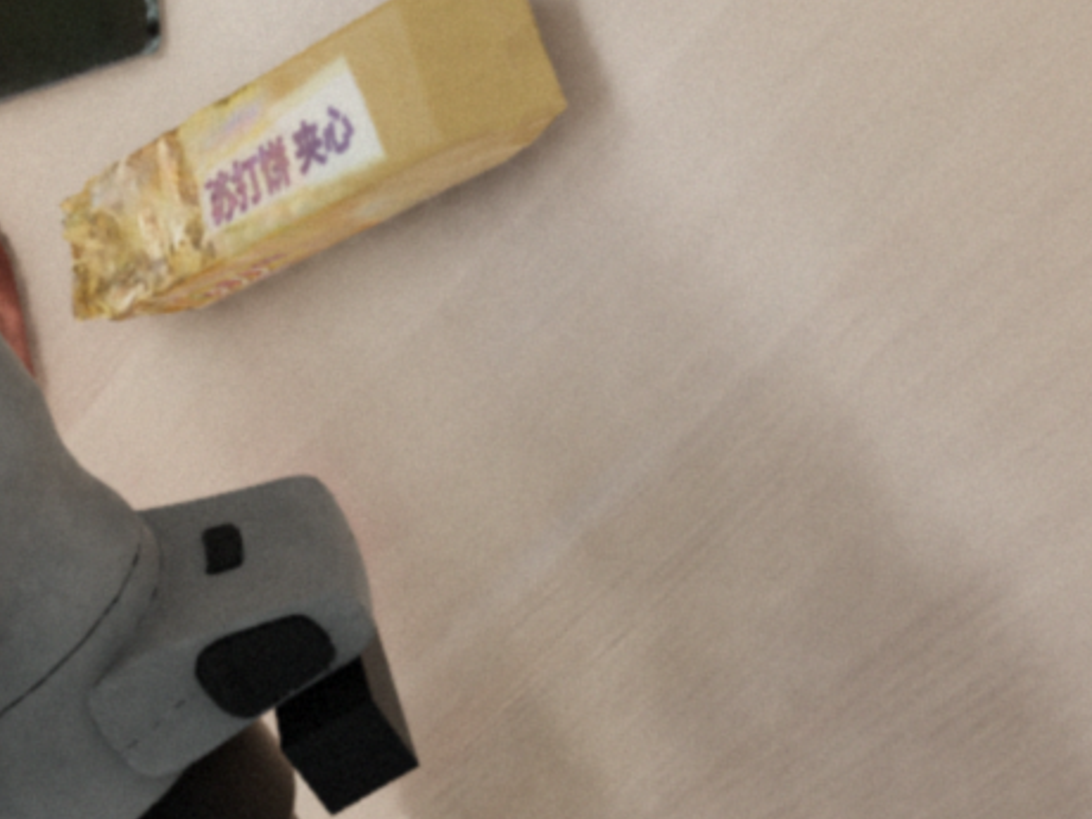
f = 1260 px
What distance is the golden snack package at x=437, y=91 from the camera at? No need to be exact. 42 centimeters
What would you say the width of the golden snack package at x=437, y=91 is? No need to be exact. 7 centimeters
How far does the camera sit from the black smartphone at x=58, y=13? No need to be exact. 57 centimeters
